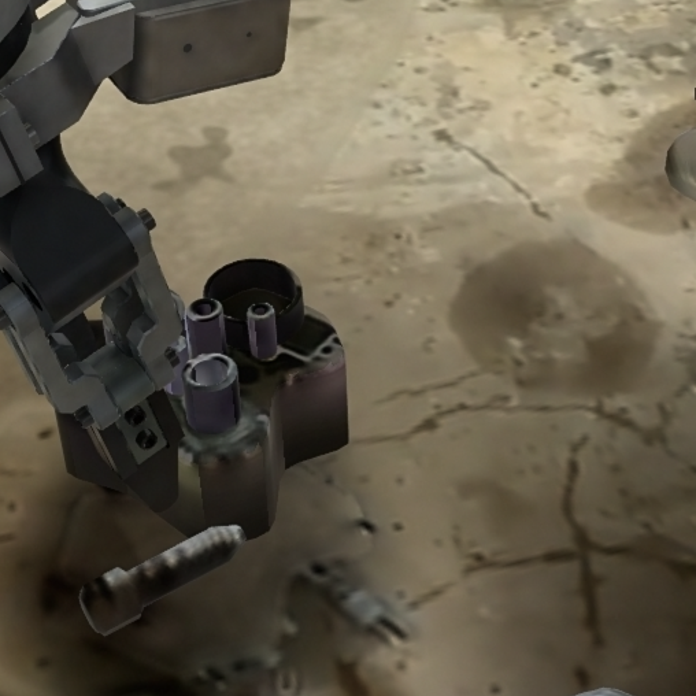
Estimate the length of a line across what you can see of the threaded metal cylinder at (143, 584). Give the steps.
True size ≈ 5.5 cm
Endpoints: (85, 615), (243, 531)
Size in the image = √((243 − 85)² + (615 − 531)²) = 179 px
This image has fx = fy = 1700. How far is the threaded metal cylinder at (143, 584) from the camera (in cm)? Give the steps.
Depth = focal length × true size / size in the image = 1700 × 5.5 / 179 = 52.2 cm
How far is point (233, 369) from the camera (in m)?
0.542
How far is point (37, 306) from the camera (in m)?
0.381
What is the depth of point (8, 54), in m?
0.362
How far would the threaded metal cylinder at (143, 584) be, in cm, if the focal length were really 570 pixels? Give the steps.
Depth = focal length × true size / size in the image = 570 × 5.5 / 179 = 17.5 cm
